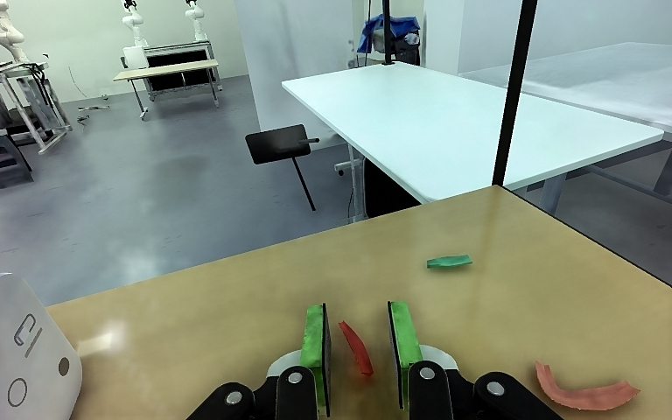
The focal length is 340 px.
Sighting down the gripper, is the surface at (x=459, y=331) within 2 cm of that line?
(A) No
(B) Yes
(A) No
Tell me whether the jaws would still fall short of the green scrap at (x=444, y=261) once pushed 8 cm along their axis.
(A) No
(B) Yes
(A) No
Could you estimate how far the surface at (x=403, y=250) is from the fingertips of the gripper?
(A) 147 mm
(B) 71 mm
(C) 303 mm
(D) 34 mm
(B) 71 mm
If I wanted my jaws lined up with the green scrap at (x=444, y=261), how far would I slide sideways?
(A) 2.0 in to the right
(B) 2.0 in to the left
(A) 2.0 in to the right
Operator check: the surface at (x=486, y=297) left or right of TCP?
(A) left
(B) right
(B) right
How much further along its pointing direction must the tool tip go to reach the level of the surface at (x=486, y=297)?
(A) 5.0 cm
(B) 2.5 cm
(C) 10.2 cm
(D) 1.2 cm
(B) 2.5 cm
